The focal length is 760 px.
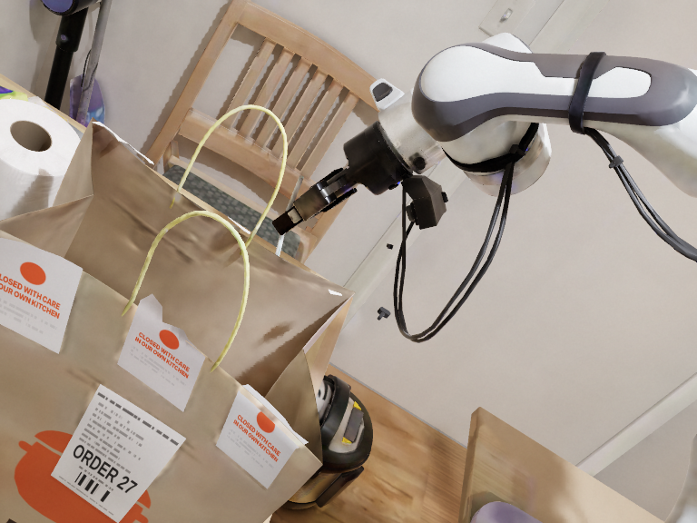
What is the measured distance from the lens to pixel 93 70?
5.940 feet

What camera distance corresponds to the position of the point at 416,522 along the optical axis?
208.4 cm

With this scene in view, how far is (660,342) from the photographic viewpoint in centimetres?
203.7

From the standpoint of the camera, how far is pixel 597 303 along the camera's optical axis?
201.6 cm

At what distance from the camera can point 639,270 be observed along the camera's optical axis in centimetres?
193.7

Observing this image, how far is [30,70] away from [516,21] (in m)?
1.231

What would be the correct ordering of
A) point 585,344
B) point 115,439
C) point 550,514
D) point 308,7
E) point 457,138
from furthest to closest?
1. point 585,344
2. point 308,7
3. point 550,514
4. point 457,138
5. point 115,439

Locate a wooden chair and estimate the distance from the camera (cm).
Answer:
[279,32], 176.8 cm

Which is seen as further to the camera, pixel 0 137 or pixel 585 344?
pixel 585 344

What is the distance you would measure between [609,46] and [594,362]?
889 mm

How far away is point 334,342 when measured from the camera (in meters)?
1.232

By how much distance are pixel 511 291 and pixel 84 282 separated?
5.417 feet

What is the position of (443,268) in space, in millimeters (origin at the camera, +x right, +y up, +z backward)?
(259, -19, -2065)

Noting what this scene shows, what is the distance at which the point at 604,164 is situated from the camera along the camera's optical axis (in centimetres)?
181.1

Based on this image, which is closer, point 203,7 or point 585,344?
point 203,7

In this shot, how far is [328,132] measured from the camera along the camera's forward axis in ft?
6.133

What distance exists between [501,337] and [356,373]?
0.471 meters

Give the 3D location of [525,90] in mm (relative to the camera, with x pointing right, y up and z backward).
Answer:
(156, 152, -669)
